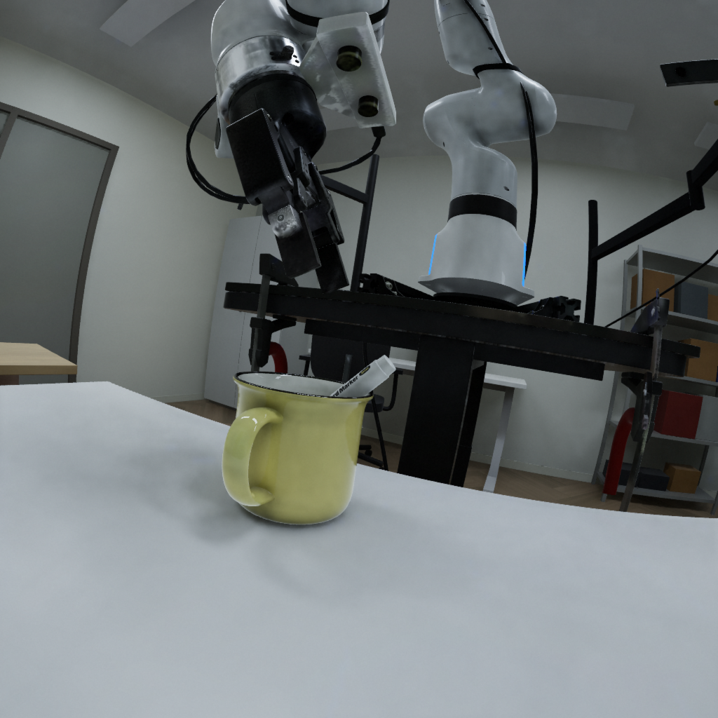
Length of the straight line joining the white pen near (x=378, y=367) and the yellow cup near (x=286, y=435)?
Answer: 7.3 cm
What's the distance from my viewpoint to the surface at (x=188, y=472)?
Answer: 25.8 cm
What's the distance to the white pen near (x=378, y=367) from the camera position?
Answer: 23.3 cm
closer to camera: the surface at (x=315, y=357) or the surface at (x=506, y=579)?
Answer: the surface at (x=506, y=579)
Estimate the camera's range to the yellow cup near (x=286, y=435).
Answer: 20.5 cm
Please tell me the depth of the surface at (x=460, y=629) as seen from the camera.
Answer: 12.9 cm
